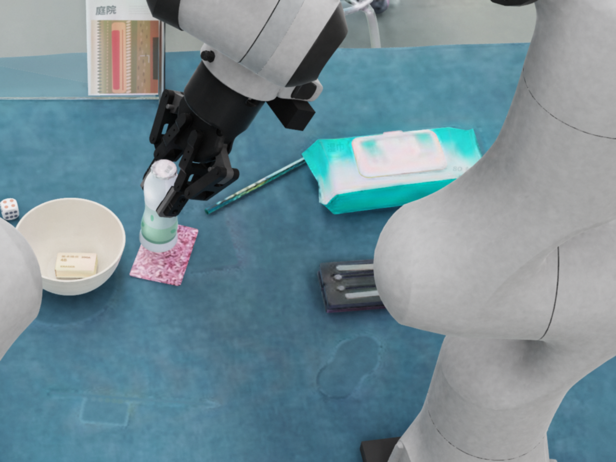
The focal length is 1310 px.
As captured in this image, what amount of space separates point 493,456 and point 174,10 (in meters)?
0.471

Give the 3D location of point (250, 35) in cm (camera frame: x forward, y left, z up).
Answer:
(113.3, 5.0, 16.8)

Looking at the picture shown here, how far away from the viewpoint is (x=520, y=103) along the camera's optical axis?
886mm

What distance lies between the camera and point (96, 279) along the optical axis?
53.17 inches

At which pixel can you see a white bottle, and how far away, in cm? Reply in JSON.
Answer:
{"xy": [166, 237], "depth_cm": 140.0}

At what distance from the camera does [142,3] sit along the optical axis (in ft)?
4.917

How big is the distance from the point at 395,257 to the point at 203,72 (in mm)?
381

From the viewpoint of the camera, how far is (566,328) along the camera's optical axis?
994 millimetres

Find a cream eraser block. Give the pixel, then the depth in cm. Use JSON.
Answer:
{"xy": [76, 268], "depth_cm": 139.3}

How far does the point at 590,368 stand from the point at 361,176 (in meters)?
0.509

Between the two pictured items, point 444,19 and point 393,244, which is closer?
point 393,244

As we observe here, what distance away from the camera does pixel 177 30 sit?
9.135 feet

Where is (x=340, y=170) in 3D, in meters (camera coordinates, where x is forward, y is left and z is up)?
(1.495, -0.036, 0.069)

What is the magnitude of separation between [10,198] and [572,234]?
741 millimetres

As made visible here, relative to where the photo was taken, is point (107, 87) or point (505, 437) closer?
point (505, 437)

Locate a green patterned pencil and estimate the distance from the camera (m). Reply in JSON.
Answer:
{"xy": [254, 186], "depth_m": 1.515}

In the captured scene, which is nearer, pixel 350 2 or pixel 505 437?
pixel 505 437

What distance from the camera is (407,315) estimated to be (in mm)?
990

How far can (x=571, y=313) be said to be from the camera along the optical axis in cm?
98.2

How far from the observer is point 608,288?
3.204 ft
